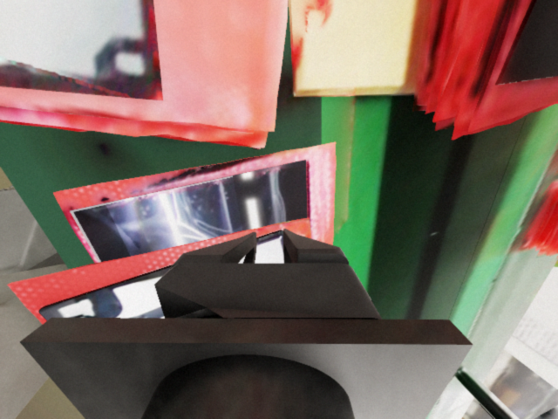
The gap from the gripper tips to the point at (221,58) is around 14.1 cm.
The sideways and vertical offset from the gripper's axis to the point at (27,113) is 17.2 cm left and 9.5 cm up.
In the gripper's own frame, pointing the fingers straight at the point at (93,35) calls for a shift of 10.7 cm left and 13.7 cm up.
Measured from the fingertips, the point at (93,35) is 17.5 cm away.
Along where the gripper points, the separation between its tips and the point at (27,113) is 1.1 cm.
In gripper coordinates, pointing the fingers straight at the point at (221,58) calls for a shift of 3.5 cm left and 13.3 cm up.
